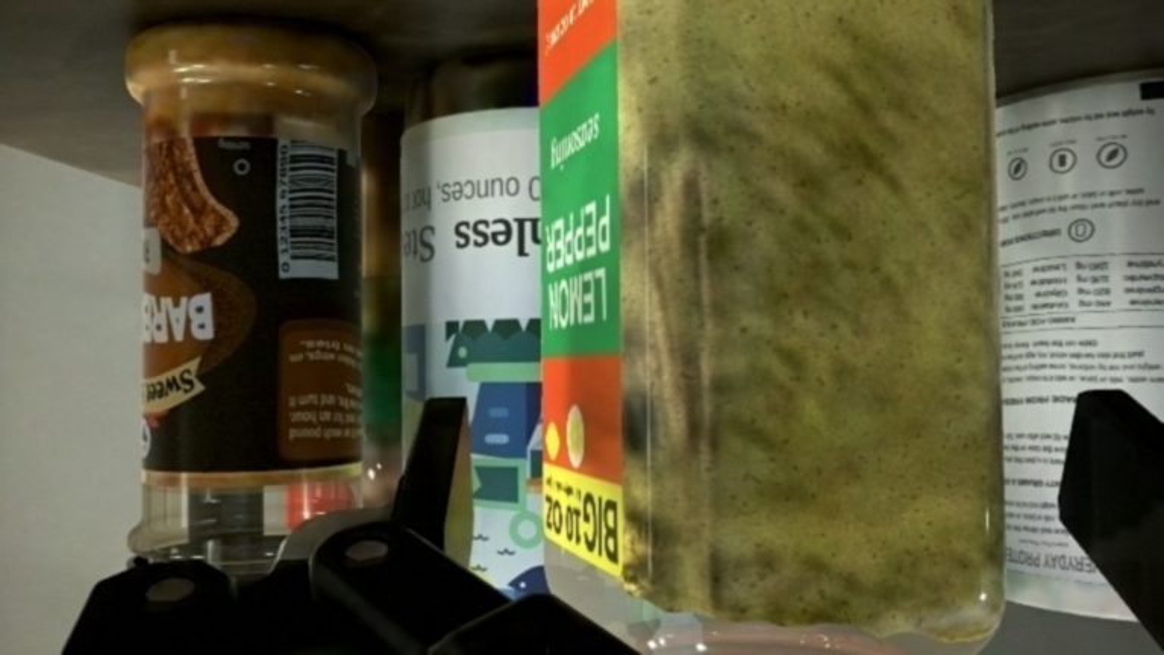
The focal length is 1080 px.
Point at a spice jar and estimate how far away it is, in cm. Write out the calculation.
Position in the image: (235, 410)
Edge pixels: (142, 295), (362, 295)
Size in pixels = 362 - 142 = 220 px
Physical size ~ 4.7 cm
Depth = focal length * physical size / size in pixels = 1080 * 4.7 / 220 = 23.1 cm
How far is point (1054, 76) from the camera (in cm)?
28.7
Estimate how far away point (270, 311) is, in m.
0.230
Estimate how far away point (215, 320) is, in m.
0.228
